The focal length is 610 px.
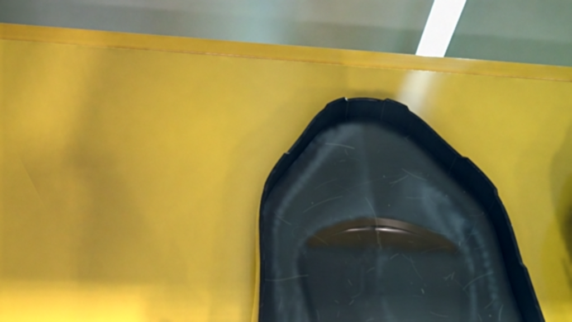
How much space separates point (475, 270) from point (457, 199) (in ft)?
0.144

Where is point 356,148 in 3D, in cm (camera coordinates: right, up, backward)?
(4.1, 0.7, -35.1)

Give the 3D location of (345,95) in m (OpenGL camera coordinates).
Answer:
(0.038, 0.042, -0.390)

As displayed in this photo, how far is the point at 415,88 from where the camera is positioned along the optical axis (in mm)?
401

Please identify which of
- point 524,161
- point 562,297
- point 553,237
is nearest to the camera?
point 562,297

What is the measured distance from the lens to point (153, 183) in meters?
0.331

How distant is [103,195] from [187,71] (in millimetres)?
106

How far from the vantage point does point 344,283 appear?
0.300 m

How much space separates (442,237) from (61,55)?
0.257 m

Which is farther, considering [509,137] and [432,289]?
[509,137]

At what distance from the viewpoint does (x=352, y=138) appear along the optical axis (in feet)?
1.165

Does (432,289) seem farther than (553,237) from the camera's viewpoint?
No

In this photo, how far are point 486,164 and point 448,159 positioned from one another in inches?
1.70

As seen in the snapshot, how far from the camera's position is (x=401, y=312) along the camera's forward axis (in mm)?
293

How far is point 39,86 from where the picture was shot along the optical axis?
36.7 cm

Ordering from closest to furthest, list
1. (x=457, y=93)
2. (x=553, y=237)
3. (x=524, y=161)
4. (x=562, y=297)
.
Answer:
(x=562, y=297) → (x=553, y=237) → (x=524, y=161) → (x=457, y=93)

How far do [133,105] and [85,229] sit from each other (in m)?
0.089

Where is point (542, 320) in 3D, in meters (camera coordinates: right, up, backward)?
(0.109, -0.068, -0.259)

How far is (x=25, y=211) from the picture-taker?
31.2 cm

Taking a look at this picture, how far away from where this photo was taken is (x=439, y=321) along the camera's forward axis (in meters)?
0.288

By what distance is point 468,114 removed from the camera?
391mm

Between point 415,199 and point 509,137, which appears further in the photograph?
point 509,137
